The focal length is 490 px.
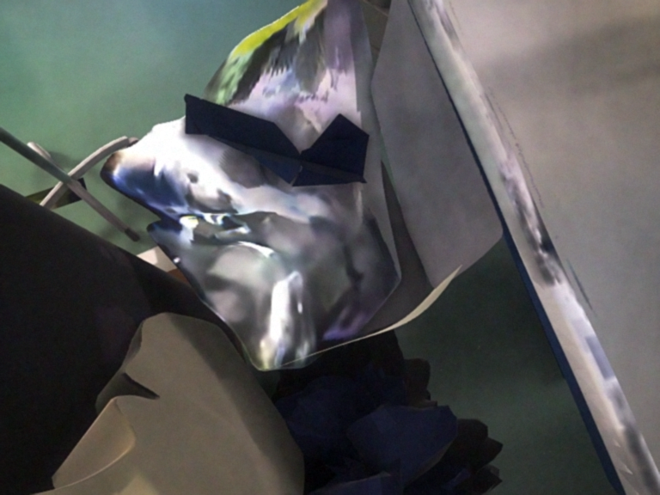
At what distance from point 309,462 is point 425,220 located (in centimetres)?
43.7

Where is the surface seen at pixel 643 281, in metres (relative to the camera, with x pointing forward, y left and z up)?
(0.411, -0.265, -0.029)

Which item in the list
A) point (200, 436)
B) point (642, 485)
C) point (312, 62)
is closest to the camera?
point (200, 436)

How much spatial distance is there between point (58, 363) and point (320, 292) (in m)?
0.338

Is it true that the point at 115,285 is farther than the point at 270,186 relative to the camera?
No

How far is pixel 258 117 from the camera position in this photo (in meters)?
0.661

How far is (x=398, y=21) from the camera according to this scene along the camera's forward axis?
0.540 meters

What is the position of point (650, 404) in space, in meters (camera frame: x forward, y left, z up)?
(0.390, -0.257, -0.126)

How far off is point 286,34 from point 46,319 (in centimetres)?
44.6

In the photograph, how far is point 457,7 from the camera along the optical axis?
0.463 m

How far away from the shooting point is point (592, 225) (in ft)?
1.378

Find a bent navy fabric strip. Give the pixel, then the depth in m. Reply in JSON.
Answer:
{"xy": [246, 132], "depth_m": 0.642}

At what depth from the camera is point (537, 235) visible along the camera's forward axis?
42.0cm

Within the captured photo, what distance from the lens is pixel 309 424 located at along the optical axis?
29.12 inches

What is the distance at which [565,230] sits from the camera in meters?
0.418

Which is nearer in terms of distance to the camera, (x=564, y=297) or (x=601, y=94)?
(x=564, y=297)

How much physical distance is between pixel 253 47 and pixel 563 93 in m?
0.358

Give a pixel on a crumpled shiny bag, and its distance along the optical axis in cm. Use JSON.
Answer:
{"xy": [365, 276], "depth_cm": 66.0}

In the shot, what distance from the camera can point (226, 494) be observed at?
26.6cm
